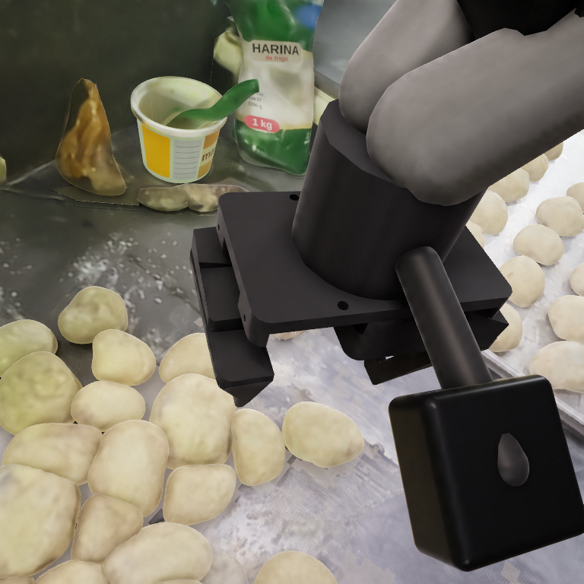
**Question:** Does the camera see the surface at x=574, y=516 at a greater distance than the pale dough ball near x=261, y=453?
[1] No
[2] Yes
**Answer:** [1]

**Question:** Of the surface at x=55, y=165 and the surface at x=530, y=115, which sits deeper in the scene?
[1] the surface at x=530, y=115
[2] the surface at x=55, y=165
**Answer:** [2]

**Question:** I need the actual distance from the surface at x=55, y=165 to the pale dough ball near x=261, y=453, not the on-screen one.
[1] 0.952 m
[2] 0.457 m
[3] 1.981 m
**Answer:** [2]

**Question:** i need the depth for the surface at x=495, y=19
[1] 0.182 m
[2] 0.121 m
[3] 0.274 m
**Answer:** [2]

**Question:** which of the surface at x=318, y=506 and the surface at x=198, y=272 does the camera see from farther away
[1] the surface at x=198, y=272
[2] the surface at x=318, y=506
**Answer:** [2]

**Question:** Tell me the distance between the surface at x=318, y=506 and the surface at x=574, y=516.
[1] 0.242 m
[2] 0.343 m
**Answer:** [2]

**Question:** What depth would a depth sensor at the camera report for the surface at x=340, y=362?
[1] 0.536 m
[2] 0.792 m
**Answer:** [1]

